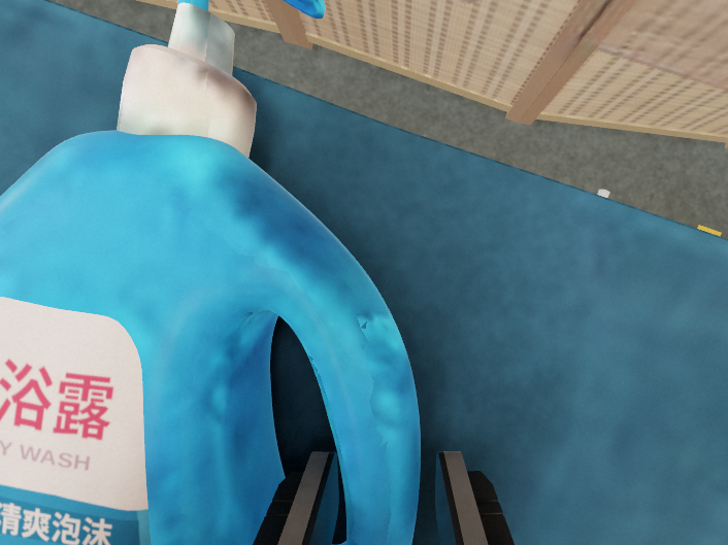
If I wanted my jaws lined up with the surface at 708,317, how far would I slide sideways?
a: 0.121 m to the left
b: 0.121 m to the right
b
If I wanted my jaws lined up with the surface at 176,111, how far would I slide sideways?
a: 0.050 m to the right
b: 0.050 m to the left
b
If I wanted my jaws lined up with the surface at 604,345, how far would I slide sideways?
a: 0.082 m to the left
b: 0.082 m to the right
b
What's the image-vertical offset of the surface at 604,345 from the gripper's line in the wrist camera?
a: 0.027 m down
b: 0.027 m up
b
